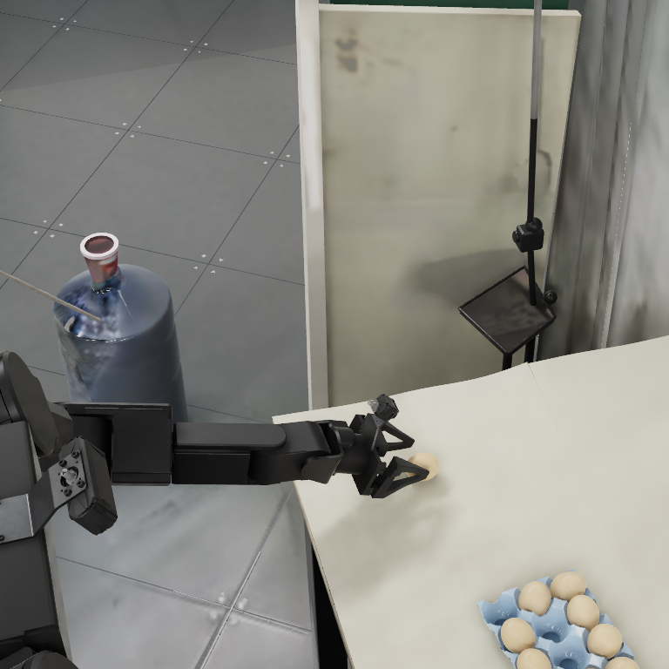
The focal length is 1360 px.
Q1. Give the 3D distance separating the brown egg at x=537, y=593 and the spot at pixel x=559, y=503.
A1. 0.7 feet

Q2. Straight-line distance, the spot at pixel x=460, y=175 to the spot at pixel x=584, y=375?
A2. 2.2 feet

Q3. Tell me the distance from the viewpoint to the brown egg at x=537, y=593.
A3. 5.7 feet

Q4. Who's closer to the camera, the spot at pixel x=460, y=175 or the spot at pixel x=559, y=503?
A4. the spot at pixel x=559, y=503

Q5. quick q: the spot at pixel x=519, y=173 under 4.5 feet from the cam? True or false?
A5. false

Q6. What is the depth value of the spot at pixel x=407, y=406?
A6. 6.8 feet

